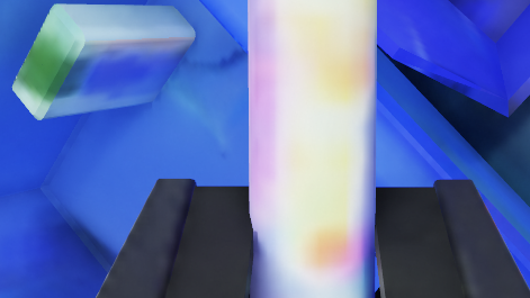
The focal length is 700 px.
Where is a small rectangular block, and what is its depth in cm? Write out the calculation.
Pixel: (119, 69)
Endpoints: (23, 62), (178, 62)
Size in the image = 178 − 23 = 155 px
Physical size ≈ 5.5 cm
Distance = focal length × physical size / size in the image = 700 × 5.5 / 155 = 24.8 cm
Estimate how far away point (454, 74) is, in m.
0.165
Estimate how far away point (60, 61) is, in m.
0.211
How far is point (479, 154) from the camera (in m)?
0.213
